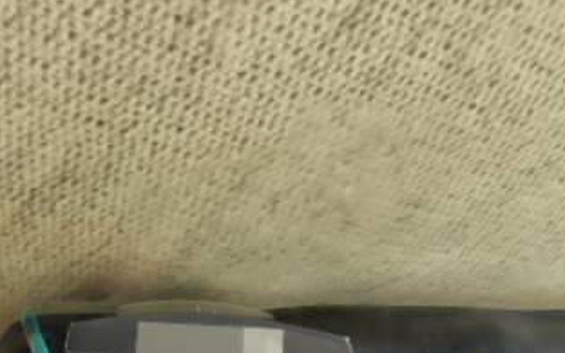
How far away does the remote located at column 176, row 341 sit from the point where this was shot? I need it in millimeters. 146 mm from the camera.
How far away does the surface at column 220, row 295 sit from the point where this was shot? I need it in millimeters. 290 mm from the camera.
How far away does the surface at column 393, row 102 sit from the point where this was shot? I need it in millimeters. 215 mm from the camera.
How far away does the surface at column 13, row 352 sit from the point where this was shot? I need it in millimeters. 276 mm from the camera.
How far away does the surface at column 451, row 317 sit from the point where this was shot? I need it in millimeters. 310 mm from the camera.
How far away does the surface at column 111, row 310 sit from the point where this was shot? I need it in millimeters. 297 mm from the camera.
